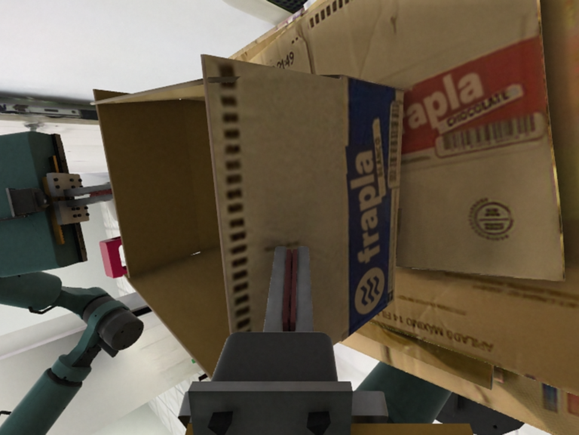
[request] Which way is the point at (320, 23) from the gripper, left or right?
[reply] Right, no doubt.
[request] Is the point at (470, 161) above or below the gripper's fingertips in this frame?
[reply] The point at (470, 161) appears above the gripper's fingertips in the frame.
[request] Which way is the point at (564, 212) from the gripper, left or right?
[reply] Right, no doubt.
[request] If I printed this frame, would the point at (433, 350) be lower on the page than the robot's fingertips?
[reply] Yes.
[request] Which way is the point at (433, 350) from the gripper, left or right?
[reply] Right, no doubt.
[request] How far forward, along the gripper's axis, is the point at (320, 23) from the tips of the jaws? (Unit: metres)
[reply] About 0.251 m along the axis.
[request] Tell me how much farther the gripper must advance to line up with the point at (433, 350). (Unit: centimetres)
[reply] About 6.1 cm.
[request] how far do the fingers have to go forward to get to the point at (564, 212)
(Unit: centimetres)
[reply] About 6.4 cm, forward only.
